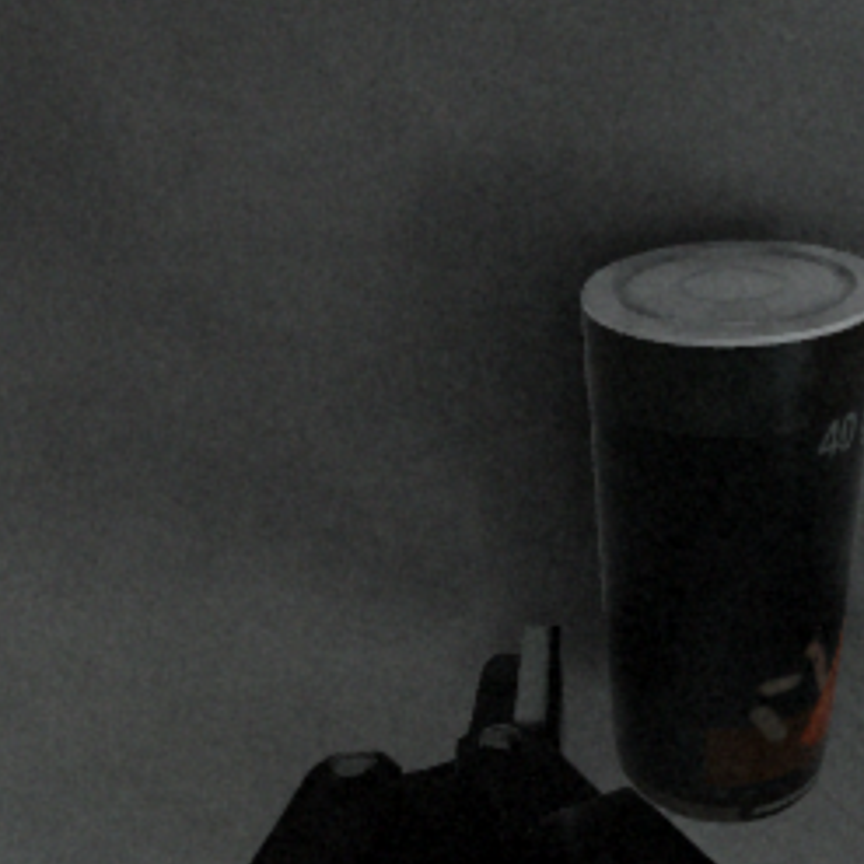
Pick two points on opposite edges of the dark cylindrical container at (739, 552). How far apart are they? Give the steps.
True size ≈ 3.8 cm
Opposite edges: (598, 534), (852, 568)
Apparent size = √((852 − 598)² + (568 − 534)²) = 256 px
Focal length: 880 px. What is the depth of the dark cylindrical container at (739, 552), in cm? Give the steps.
Distance from the camera = focal length × true size ÷ apparent size = 880 × 3.8 ÷ 256 = 13.1 cm
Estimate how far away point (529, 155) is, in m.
0.130
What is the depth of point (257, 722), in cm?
19.6
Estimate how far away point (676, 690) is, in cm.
13.8
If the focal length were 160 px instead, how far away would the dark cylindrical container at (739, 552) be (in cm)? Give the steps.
Distance from the camera = focal length × true size ÷ apparent size = 160 × 3.8 ÷ 256 = 2.4 cm
